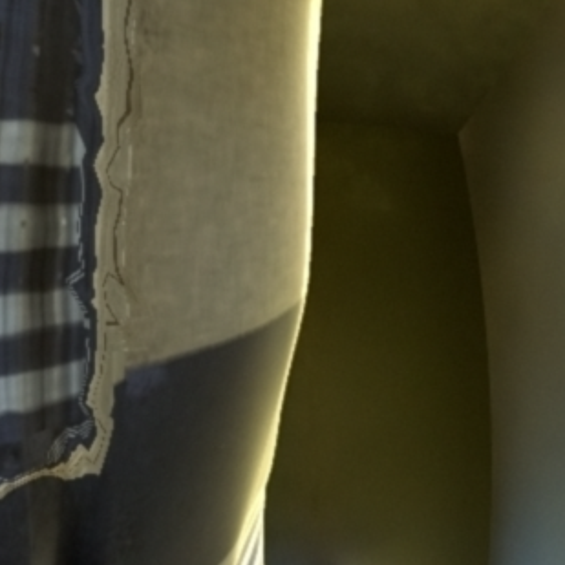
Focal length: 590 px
Q1. Nearer to camera: the spot at 13,159, or the spot at 185,42?
A1. spot at 13,159

Q2. How far away does the spot at 99,364 sit from the point where this was shot, in inches? Leave out the unit.
A2. 3.0

Q3. I need to know which of the spot at 172,202 and the spot at 11,187 is farther from the camera.
A3. spot at 172,202

Q4. Guess how far the spot at 90,384 is from the lens. Report lengths in inches. Leave out the unit.
A4. 3.0

Q5. What's the camera depth reading for the spot at 33,28, in inches? Leave out the unit.
A5. 2.3

